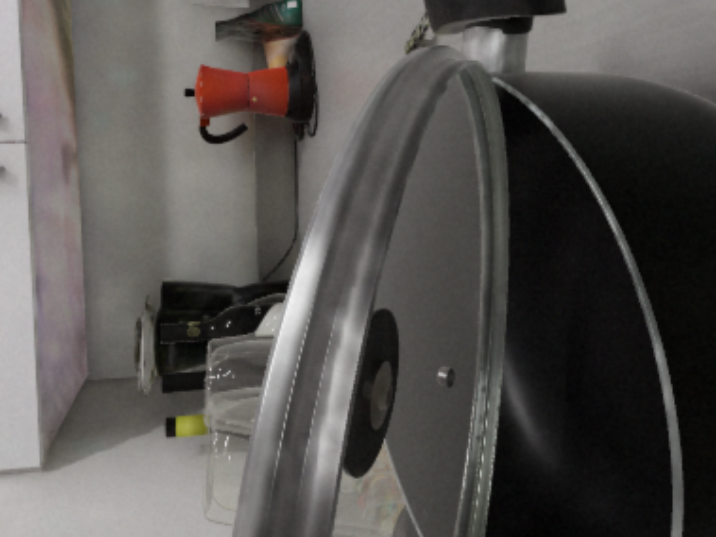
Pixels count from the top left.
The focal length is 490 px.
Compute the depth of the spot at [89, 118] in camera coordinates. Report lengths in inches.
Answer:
37.4
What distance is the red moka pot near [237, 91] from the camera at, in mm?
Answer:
863
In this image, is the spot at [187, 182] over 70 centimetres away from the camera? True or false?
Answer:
True.
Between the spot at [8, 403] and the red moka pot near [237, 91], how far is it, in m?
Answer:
0.649
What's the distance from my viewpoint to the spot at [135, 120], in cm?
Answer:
98.2
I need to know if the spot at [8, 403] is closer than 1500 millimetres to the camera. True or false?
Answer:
True.
